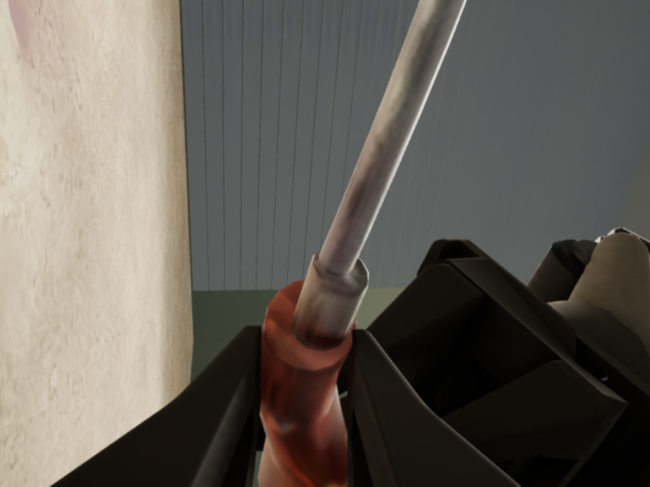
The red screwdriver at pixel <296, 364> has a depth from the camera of 0.103 metres.
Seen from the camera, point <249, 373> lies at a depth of 0.094 metres.
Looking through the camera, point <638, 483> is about 0.167 metres away.
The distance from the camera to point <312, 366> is 0.103 metres.
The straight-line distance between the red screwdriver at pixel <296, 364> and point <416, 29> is 0.057 metres.
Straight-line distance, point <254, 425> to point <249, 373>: 0.016 metres.
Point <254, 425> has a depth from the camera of 0.106 metres.
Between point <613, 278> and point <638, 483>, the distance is 0.098 metres.
